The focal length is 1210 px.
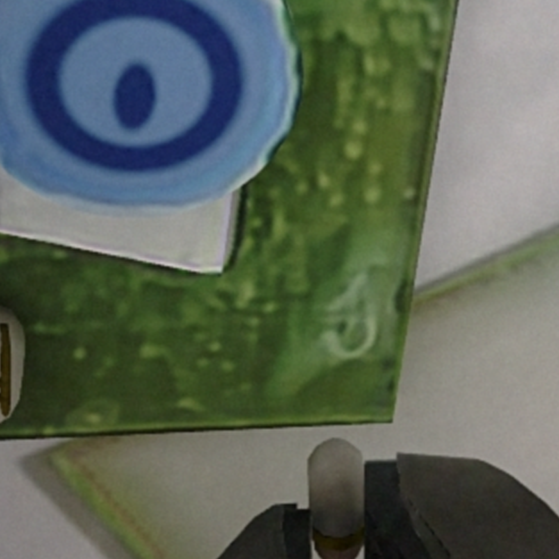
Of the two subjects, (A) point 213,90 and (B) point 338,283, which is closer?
(A) point 213,90

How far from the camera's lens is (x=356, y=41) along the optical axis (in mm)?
113

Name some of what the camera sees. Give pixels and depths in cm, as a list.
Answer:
- blue round disc (104, 66): 10.4 cm

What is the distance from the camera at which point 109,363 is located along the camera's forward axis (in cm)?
13.4

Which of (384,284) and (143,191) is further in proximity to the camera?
(384,284)

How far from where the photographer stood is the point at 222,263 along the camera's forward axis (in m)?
0.125

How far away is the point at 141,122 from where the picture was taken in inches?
4.23

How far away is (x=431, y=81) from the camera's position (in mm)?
117

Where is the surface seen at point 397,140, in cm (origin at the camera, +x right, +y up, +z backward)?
(1.2, 1.4, -12.1)

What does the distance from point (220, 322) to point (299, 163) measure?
2.2 centimetres

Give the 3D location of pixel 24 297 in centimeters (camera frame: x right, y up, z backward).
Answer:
(-2.6, -0.2, -12.7)

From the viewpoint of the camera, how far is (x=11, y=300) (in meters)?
0.127

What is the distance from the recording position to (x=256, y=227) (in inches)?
4.94

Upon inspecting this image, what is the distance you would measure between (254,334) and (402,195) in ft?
0.077

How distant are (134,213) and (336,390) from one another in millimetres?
39

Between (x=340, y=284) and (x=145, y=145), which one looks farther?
(x=340, y=284)

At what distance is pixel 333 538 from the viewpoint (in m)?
0.114
